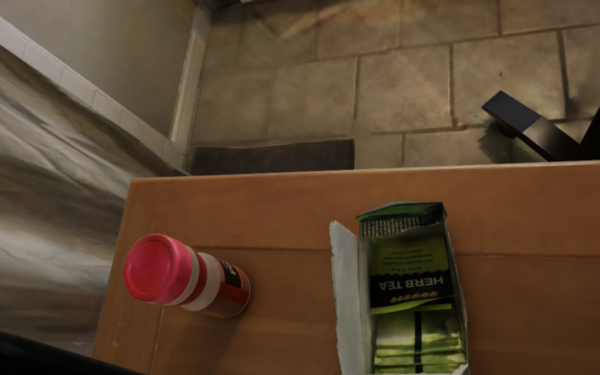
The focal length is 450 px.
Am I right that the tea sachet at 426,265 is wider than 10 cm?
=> No.
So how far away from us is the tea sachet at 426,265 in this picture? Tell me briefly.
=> From the viewpoint of this photo, the tea sachet at 426,265 is 37.8 cm away.
